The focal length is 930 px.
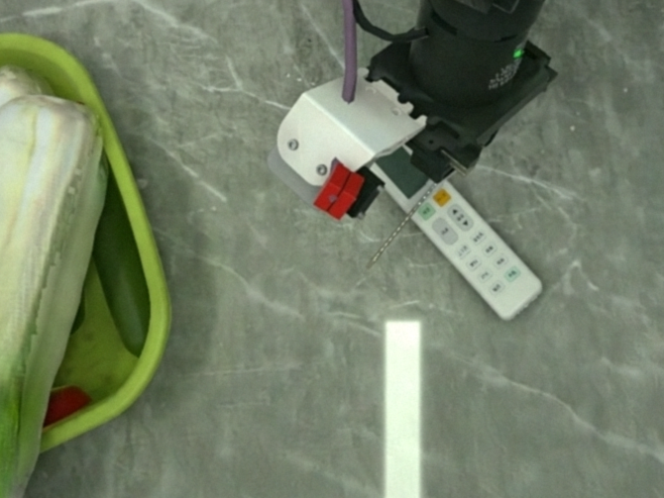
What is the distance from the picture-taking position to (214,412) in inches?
25.98

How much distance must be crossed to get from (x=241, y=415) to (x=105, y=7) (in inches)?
12.93

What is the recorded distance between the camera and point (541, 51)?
20.11 inches

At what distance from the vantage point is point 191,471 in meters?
0.66

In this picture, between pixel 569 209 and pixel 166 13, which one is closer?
pixel 569 209

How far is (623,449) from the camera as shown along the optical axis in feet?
1.96

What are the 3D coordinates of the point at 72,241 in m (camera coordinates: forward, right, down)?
(0.593, -0.162, -0.005)

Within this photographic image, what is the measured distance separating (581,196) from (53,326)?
0.35 m

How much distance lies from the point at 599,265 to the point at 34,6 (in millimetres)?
473

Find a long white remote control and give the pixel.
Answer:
(450, 237)

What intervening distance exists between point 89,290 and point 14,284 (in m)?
0.12

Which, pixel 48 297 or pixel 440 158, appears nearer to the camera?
pixel 440 158

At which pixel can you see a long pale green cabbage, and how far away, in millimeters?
[1,341], 565 millimeters

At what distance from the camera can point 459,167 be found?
1.562ft

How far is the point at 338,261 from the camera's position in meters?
0.66

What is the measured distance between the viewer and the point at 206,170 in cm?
68.5

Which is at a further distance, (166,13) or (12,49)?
(166,13)

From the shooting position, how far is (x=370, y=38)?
0.67 metres

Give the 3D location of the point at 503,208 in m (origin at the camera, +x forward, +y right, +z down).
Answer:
(0.634, 0.118, -0.028)
